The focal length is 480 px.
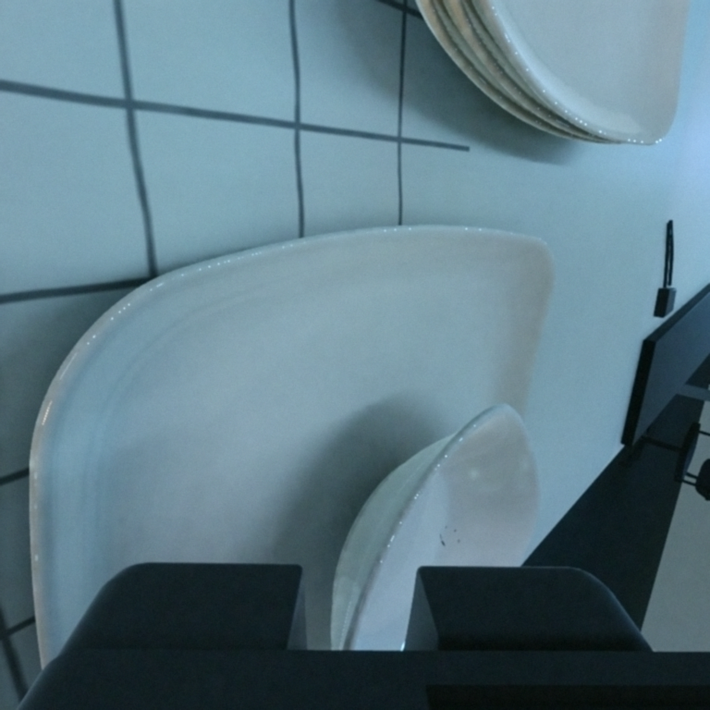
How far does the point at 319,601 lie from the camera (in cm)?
19.0

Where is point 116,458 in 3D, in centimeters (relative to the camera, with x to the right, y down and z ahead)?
(-5.6, 2.4, 11.1)

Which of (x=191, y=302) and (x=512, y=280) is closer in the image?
(x=191, y=302)

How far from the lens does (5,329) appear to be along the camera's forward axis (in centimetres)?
10.0

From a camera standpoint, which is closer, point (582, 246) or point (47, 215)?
point (47, 215)

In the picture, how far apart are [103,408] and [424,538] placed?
0.148m

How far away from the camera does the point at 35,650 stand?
0.121m

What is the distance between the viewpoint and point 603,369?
0.445 meters

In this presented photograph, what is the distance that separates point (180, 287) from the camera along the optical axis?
0.322 feet

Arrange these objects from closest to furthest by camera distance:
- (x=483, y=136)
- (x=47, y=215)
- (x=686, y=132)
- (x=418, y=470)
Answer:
(x=47, y=215) < (x=418, y=470) < (x=483, y=136) < (x=686, y=132)

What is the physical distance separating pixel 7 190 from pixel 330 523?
14.4cm

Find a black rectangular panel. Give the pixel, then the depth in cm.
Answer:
(659, 377), 59.0 cm

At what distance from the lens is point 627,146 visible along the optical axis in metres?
0.349

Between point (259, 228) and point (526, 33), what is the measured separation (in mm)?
122

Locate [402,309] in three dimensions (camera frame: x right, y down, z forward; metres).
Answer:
(0.019, -0.018, 0.186)

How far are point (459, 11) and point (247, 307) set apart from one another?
9.4 centimetres

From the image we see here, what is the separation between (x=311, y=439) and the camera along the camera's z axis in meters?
0.165

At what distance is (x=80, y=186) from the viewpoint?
10.4cm
